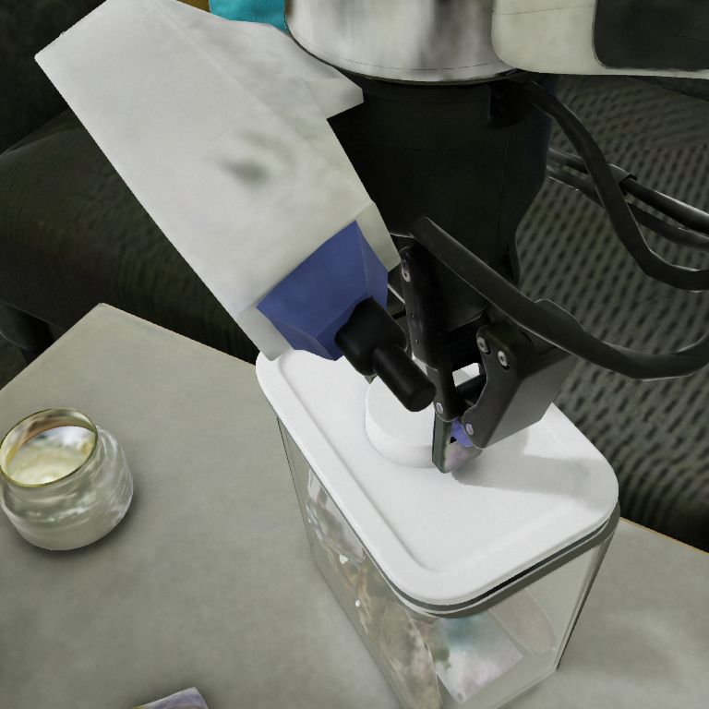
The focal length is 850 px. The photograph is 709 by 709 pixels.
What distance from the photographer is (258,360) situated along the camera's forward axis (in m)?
0.400

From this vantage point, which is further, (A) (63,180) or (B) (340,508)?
(A) (63,180)

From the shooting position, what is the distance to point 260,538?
1.733ft

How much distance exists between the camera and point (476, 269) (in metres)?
0.160

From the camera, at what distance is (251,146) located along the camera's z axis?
193 mm

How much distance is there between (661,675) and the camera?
1.496 ft

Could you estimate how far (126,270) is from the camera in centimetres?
80.3

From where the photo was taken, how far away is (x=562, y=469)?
1.159 feet

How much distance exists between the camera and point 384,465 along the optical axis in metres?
0.358

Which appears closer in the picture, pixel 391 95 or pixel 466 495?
pixel 391 95

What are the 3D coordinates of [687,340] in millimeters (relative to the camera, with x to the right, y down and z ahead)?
(277, -12, 708)

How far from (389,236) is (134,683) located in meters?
0.377

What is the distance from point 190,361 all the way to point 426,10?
47.0 cm

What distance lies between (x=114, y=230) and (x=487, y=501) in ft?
1.890

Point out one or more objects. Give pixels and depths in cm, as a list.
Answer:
- glass jar (40,489): 49.1 cm

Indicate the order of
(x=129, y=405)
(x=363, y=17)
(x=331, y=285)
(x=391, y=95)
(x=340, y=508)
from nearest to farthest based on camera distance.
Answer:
1. (x=331, y=285)
2. (x=363, y=17)
3. (x=391, y=95)
4. (x=340, y=508)
5. (x=129, y=405)

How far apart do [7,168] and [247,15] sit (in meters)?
0.305

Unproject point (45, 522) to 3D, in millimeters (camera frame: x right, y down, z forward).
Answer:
(-182, 99, 501)
